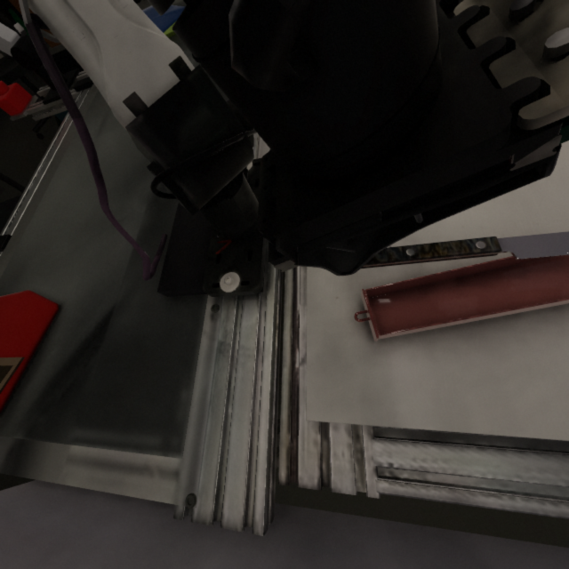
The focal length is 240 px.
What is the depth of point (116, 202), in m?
0.426
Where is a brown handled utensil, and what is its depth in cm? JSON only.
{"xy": [546, 247], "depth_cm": 16.3}
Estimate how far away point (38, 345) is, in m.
0.342
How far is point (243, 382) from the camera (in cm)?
25.3
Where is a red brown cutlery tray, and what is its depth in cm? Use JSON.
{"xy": [438, 295], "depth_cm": 23.5}
